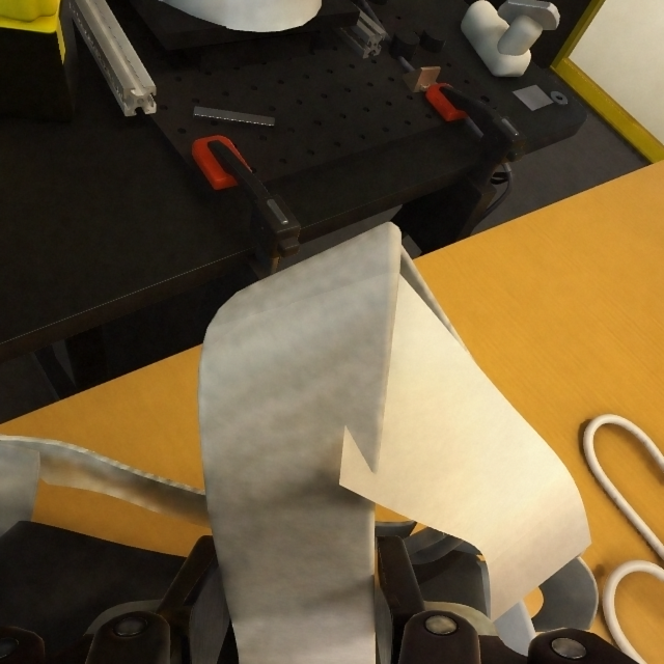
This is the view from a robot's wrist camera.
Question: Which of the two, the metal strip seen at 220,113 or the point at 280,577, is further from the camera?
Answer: the metal strip seen at 220,113

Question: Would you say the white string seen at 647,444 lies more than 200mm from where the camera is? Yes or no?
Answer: yes

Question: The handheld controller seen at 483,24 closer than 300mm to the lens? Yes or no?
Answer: no

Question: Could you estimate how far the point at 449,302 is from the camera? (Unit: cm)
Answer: approximately 43.2cm

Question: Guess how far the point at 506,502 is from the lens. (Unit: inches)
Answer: approximately 5.3in

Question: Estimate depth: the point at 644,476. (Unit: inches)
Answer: approximately 15.5in

